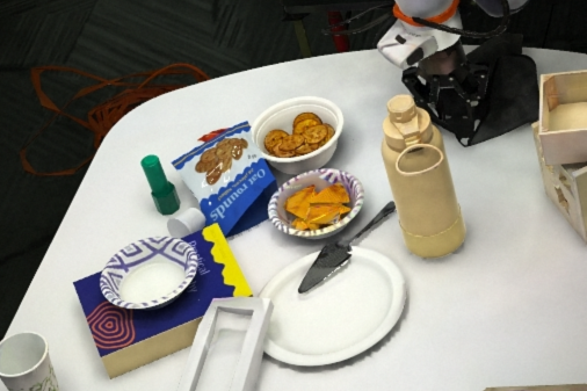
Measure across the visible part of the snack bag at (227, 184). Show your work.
Physical span ≈ 12.6 cm
Opposite edges: (198, 201), (266, 163)
Span in the image = √((266 − 198)² + (201 − 163)²) = 78 px
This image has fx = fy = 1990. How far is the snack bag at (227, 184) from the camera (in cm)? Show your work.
Distance = focal length × physical span / span in the image = 1990 × 12.6 / 78 = 321.5 cm
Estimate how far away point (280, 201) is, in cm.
310.1
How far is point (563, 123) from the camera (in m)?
2.89
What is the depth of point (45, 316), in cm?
308.9
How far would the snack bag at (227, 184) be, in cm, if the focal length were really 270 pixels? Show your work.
Distance = focal length × physical span / span in the image = 270 × 12.6 / 78 = 43.6 cm
